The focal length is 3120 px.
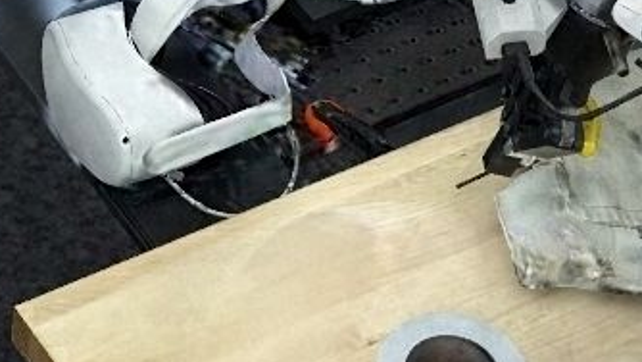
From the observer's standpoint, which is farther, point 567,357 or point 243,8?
point 243,8

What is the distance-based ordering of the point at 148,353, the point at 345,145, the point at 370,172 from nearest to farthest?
the point at 148,353
the point at 370,172
the point at 345,145

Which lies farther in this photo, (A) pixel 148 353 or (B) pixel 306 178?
(B) pixel 306 178

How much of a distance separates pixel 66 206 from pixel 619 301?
125.1 cm

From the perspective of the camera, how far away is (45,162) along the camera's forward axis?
349.4 centimetres

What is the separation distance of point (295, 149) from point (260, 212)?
0.614ft

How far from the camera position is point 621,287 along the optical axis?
7.552 ft

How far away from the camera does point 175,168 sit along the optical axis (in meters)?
2.467

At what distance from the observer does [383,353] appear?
2.049m

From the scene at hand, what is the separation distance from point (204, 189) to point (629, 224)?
362 millimetres

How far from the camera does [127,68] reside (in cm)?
244.6

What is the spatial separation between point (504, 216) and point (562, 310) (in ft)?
0.267

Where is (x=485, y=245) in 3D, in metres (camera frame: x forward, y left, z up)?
(2.331, -0.123, -0.048)

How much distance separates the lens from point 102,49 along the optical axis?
2456 millimetres

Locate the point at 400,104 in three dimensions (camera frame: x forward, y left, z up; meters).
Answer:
(2.560, -0.065, 0.062)

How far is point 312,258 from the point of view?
7.547ft

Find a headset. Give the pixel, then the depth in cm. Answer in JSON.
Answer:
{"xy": [112, 87], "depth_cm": 243.0}

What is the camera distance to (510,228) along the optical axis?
2.302 metres
